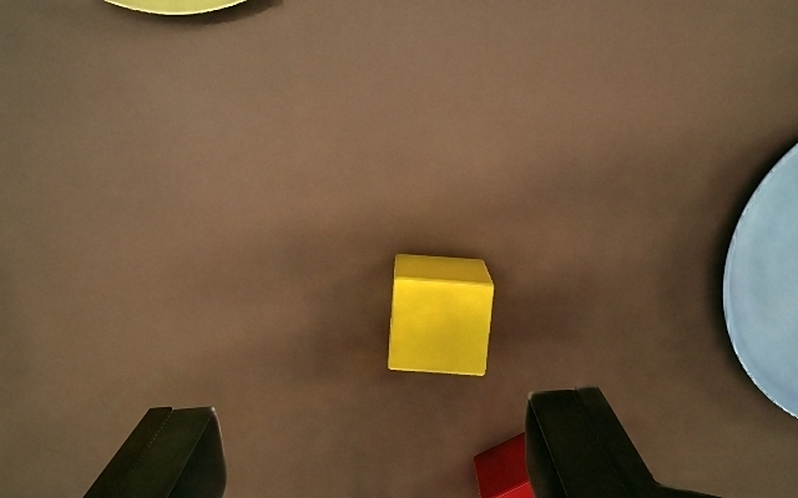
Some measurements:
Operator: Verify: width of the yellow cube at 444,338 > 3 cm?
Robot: Yes.
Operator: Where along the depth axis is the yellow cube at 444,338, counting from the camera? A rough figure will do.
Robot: Estimated at 36 cm.
